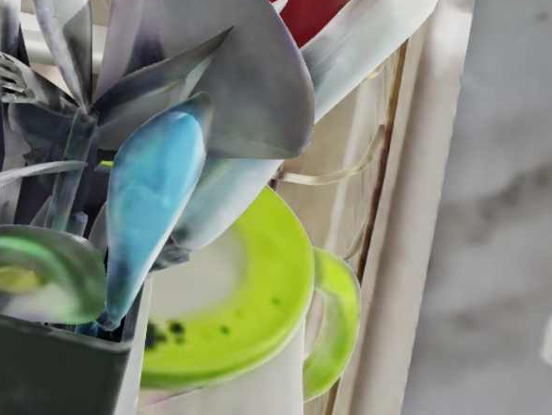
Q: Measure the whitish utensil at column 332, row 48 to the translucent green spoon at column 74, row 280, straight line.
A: ~64 millimetres.
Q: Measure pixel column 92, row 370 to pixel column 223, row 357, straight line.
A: ~115 millimetres.
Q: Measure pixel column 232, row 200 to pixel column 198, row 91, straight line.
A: ~25 millimetres.
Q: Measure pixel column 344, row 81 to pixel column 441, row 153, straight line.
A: ~407 millimetres.
